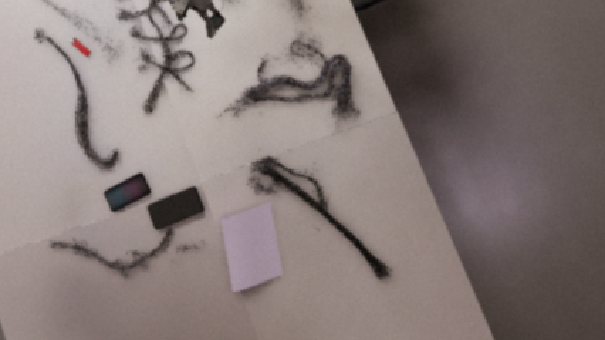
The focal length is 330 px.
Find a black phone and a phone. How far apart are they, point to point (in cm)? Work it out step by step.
Black phone: pixel (193, 205), depth ~ 97.5 cm
Phone: pixel (115, 195), depth ~ 101.0 cm
Gap in the image plane ~ 24.6 cm
Depth gap = 101.0 - 97.5 = 3.5 cm
Distance = sqrt(gap in the image plane**2 + depth gap**2) = sqrt(24.6**2 + 3.5**2) = 24.8 cm
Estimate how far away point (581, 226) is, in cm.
154.2
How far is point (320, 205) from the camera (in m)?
0.94
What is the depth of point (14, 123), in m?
1.06
